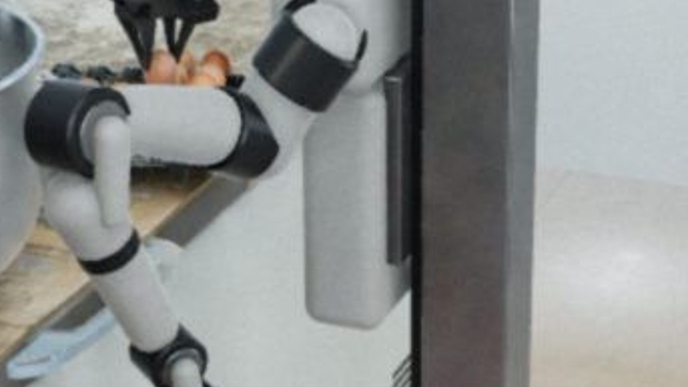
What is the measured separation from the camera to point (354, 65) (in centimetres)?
232.3

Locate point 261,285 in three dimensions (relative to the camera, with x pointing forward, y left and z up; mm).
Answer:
(2940, 105, -118)

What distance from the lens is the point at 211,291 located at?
279.5 cm

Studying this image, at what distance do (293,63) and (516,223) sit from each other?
0.339 meters

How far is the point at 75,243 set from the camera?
2.185 m

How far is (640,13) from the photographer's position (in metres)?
4.557

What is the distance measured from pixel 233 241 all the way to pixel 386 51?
0.483 meters

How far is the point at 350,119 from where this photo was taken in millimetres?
2435

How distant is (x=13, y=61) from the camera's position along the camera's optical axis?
7.991 feet

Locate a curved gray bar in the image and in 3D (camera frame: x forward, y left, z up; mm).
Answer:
[61, 351], at (2355, 289, -162)

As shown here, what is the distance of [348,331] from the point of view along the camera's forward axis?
326.2 cm

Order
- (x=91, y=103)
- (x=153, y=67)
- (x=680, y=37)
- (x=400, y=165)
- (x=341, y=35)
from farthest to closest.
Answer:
(x=680, y=37) > (x=153, y=67) > (x=400, y=165) > (x=341, y=35) > (x=91, y=103)

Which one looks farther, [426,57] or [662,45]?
[662,45]

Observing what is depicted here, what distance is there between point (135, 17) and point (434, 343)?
1.755 ft

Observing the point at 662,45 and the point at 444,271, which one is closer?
the point at 444,271

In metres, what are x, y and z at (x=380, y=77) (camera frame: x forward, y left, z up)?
(2.458, -0.038, 0.124)

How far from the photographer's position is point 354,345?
129.67 inches

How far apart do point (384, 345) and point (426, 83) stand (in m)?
1.048
